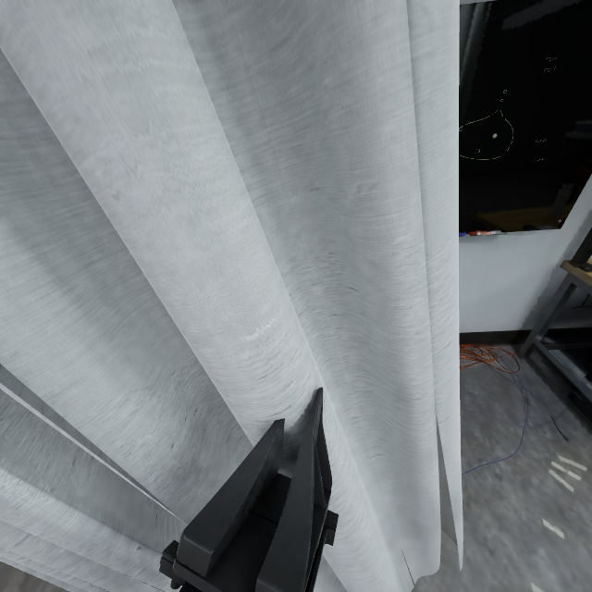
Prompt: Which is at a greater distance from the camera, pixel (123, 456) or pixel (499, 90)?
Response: pixel (499, 90)

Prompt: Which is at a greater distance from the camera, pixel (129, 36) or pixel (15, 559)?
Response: pixel (15, 559)

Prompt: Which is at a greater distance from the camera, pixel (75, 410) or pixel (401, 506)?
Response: pixel (401, 506)

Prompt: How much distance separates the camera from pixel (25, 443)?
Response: 22.9 centimeters

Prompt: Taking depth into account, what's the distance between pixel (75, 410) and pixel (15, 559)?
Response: 30.8 centimeters

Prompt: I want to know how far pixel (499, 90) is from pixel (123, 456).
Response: 162.3 centimeters

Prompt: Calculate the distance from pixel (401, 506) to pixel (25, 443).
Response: 77.9 centimeters

